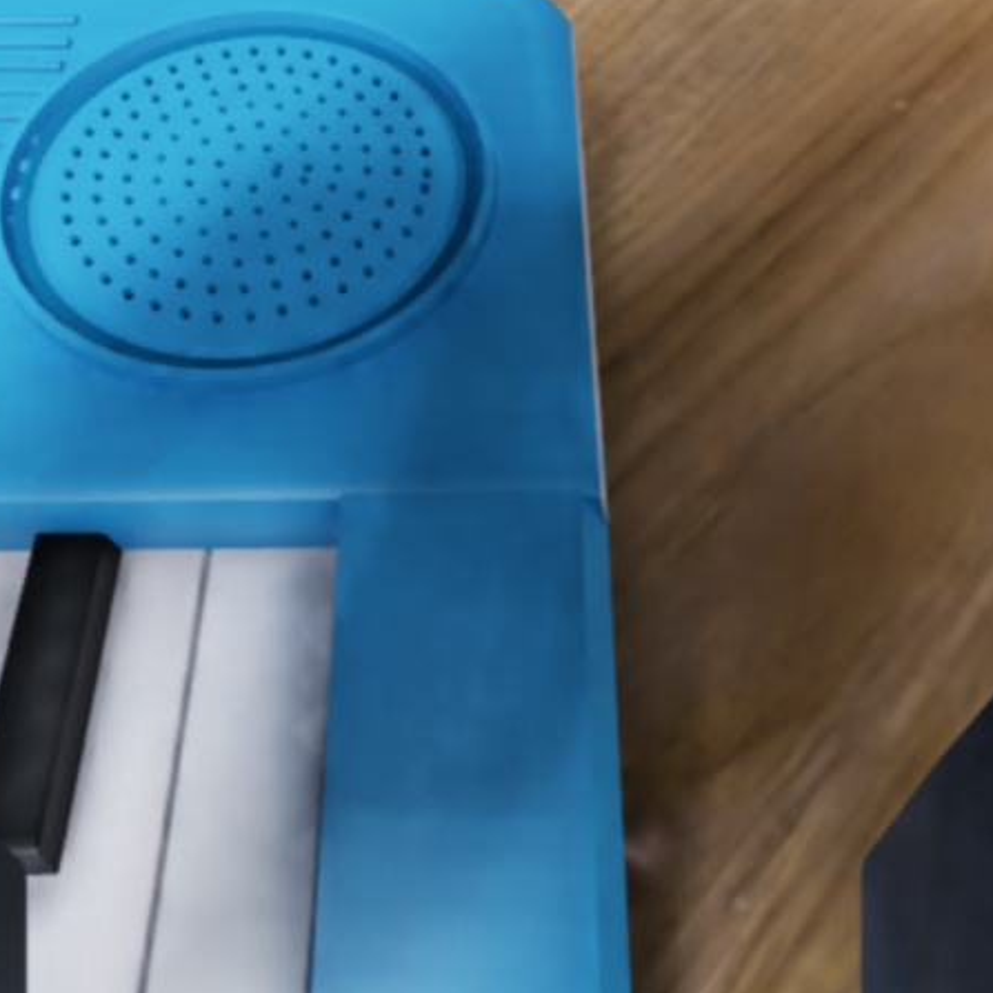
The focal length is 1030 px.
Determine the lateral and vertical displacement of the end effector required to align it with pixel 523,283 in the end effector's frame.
Move 0.005 meters right and 0.051 meters up.
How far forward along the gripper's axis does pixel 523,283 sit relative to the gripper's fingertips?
0.062 meters from the fingertips.
